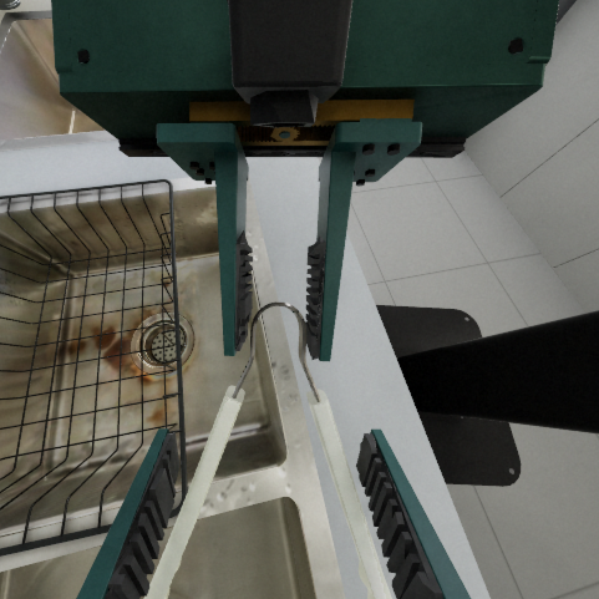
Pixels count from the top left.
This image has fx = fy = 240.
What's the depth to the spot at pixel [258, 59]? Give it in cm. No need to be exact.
around 5 cm
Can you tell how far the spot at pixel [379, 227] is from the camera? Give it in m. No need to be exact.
around 1.45 m
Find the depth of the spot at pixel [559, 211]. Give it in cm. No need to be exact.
around 146 cm
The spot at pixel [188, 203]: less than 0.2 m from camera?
no
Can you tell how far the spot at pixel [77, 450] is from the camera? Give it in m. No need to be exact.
around 0.32 m
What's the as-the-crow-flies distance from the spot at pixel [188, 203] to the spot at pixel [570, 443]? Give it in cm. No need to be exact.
around 168 cm
